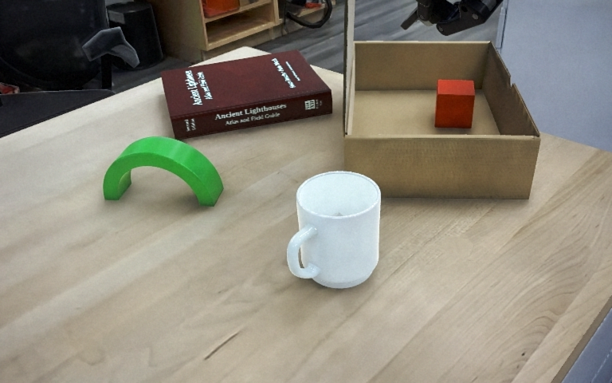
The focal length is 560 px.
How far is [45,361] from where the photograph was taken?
0.491m

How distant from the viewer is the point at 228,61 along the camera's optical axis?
0.978m

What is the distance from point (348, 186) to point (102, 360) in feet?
0.906

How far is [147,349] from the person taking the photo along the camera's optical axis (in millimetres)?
496

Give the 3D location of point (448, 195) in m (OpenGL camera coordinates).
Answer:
(0.167, -0.004, -0.659)

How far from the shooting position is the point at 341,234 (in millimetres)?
501

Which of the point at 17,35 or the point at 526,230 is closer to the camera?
the point at 526,230

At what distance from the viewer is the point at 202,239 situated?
624mm

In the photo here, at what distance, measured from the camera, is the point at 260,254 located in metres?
0.596

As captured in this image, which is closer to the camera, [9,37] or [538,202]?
[538,202]

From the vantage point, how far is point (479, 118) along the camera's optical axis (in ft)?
2.703

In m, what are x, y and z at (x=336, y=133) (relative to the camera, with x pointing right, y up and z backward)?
(0.044, 0.084, -0.816)

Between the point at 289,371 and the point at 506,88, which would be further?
the point at 506,88

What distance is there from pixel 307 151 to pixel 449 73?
28.9cm

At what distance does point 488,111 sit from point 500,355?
1.526 feet

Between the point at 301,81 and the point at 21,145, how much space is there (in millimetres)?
432

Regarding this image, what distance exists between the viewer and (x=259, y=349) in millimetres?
489
